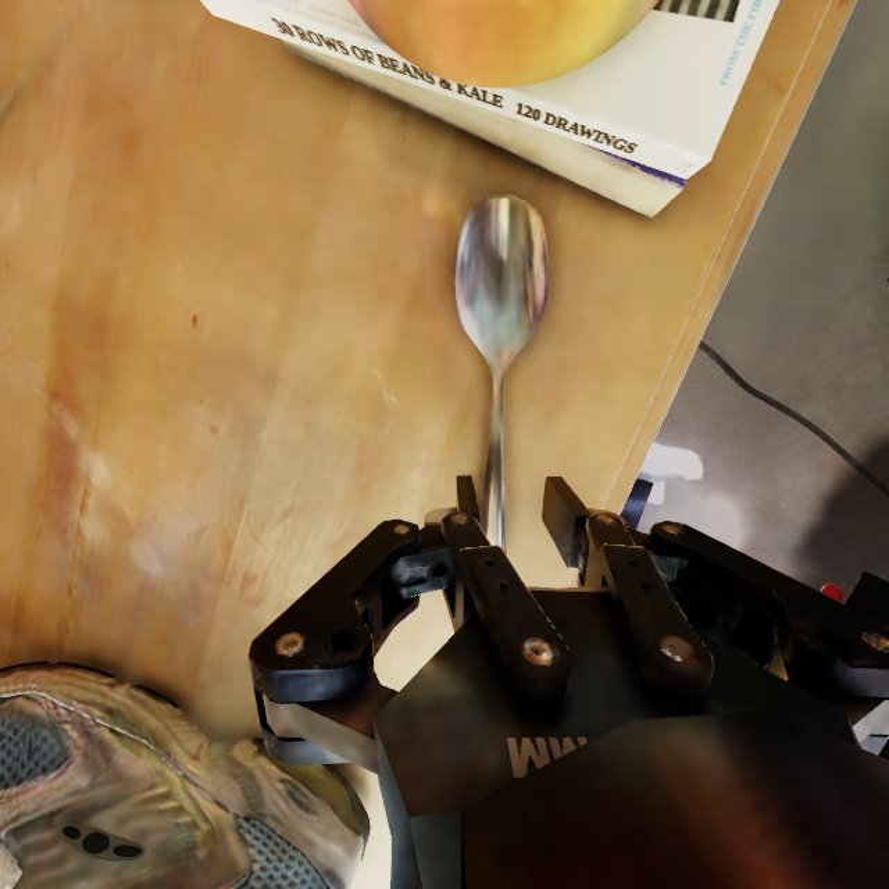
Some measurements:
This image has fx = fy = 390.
**How far are the fingers' ends from the metal spoon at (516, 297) (mm)?**
~88 millimetres

**How far are the fingers' ends from the spot at (96, 695) (mm)?**
~246 millimetres

**How far are the fingers' ends from the spot at (303, 53) (mm)?**
~201 millimetres

**How far are the fingers' ends from the spot at (486, 285) (mm)?**
~93 millimetres

